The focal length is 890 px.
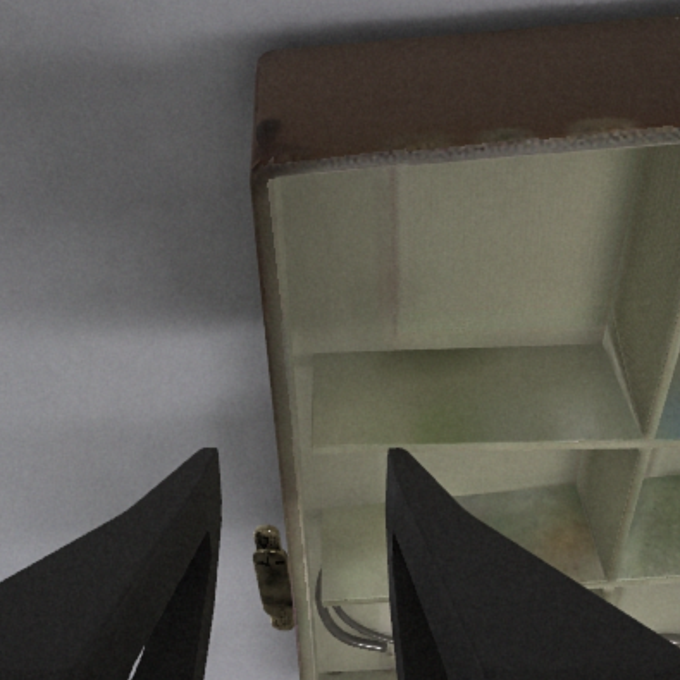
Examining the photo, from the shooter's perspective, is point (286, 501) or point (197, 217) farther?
point (197, 217)

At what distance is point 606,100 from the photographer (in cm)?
14.9

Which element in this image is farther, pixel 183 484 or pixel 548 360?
pixel 548 360

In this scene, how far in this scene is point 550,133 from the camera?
139 mm

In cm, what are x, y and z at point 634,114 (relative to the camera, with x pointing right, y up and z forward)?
(4.7, 3.6, 14.3)

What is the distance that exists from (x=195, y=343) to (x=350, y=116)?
104 mm

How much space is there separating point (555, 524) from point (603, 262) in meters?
0.081

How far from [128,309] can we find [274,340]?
0.278ft

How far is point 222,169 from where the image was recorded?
208 mm

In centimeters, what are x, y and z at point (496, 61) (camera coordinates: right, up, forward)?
(3.0, 5.4, 17.0)

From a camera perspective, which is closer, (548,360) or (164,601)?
(164,601)

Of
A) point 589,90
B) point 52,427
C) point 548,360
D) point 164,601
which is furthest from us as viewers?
point 52,427

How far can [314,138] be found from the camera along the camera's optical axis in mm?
145

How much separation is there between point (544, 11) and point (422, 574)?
12.9 cm

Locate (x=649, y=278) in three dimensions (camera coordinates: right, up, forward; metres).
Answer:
(0.069, 0.014, 0.200)

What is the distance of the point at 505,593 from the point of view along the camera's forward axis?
0.300ft

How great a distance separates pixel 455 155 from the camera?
140 mm

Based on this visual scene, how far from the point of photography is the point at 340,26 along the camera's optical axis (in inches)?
7.40

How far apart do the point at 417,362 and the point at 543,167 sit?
59 millimetres

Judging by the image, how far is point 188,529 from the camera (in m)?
0.122

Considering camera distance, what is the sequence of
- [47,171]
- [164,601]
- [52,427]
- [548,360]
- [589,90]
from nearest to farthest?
[164,601]
[589,90]
[47,171]
[548,360]
[52,427]

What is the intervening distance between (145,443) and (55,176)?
0.088 m

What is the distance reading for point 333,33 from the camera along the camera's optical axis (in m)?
0.189
